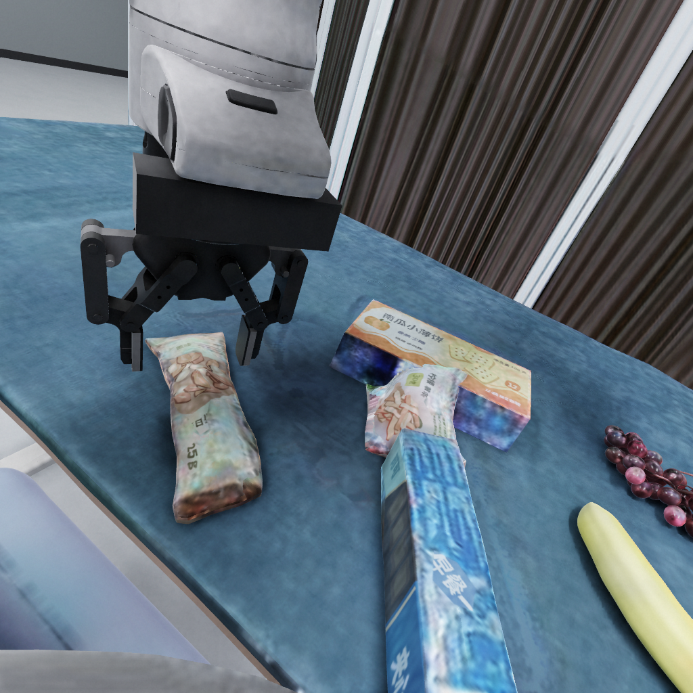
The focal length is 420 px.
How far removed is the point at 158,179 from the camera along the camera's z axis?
16.6 cm

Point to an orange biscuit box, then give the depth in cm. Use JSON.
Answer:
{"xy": [400, 336], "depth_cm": 45.4}

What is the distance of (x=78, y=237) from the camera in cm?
52.5

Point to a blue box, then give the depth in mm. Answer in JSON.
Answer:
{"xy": [446, 603], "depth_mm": 225}

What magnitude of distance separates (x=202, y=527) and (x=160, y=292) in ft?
0.501

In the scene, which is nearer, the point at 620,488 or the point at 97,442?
the point at 97,442

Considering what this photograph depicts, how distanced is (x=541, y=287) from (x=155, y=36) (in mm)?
881

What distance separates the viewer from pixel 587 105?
0.758 metres

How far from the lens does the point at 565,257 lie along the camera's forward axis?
0.864m

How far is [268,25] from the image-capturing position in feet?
0.583

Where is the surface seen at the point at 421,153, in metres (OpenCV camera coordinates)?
(0.156, -0.401, 0.878)

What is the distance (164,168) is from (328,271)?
480 mm

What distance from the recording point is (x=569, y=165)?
80.7 cm

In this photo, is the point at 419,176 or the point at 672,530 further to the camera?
the point at 419,176

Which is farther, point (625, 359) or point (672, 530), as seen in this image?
point (625, 359)

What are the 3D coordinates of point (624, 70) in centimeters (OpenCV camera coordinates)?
(47.6, -47.1, 72.0)

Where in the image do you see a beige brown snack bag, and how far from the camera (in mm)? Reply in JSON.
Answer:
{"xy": [208, 454], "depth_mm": 292}

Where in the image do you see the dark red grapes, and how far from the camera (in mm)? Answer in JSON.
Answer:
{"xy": [631, 463], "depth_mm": 424}

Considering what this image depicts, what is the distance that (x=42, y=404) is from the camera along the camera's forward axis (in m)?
0.313

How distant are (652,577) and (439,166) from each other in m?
0.792

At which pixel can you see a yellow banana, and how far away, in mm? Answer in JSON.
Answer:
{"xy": [618, 560], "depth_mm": 312}

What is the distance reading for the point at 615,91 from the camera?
73.6cm
